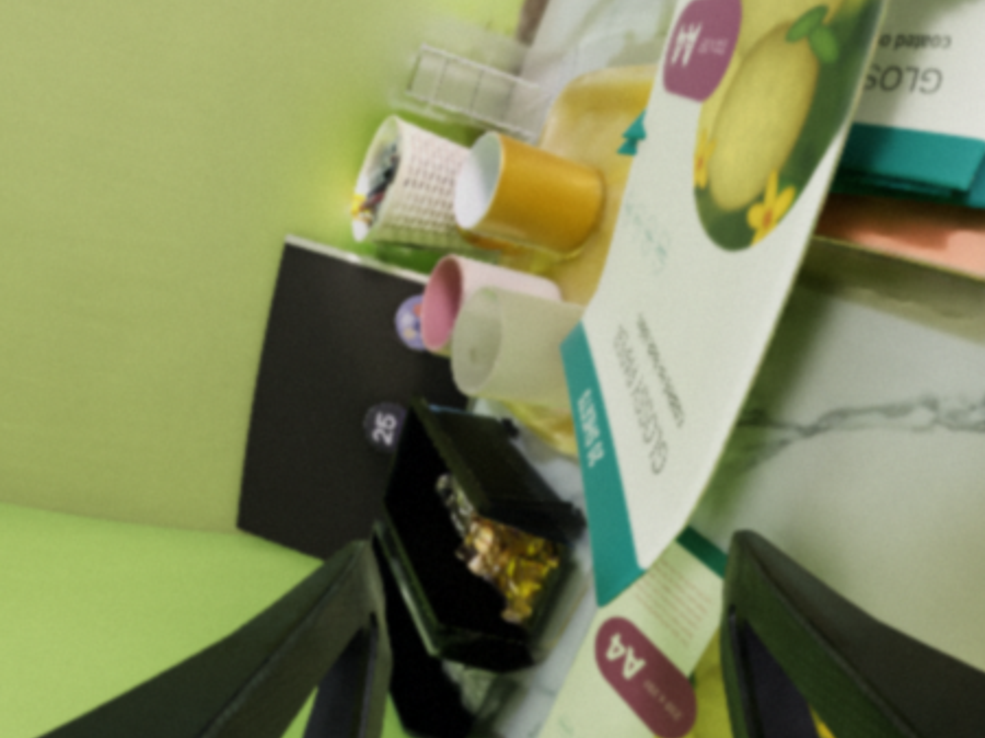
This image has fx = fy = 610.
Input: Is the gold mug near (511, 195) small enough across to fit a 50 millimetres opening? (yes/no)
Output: no
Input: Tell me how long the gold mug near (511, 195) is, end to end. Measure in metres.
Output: I make the gold mug near (511, 195) about 0.127 metres.
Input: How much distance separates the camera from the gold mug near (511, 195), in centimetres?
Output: The depth is 46.1 centimetres.
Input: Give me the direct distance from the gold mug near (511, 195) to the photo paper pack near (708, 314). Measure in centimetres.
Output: Best guess: 27.9 centimetres.
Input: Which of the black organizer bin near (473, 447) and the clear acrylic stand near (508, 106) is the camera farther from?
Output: Probably the clear acrylic stand.
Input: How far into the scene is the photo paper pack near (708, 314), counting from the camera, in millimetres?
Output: About 215 millimetres.
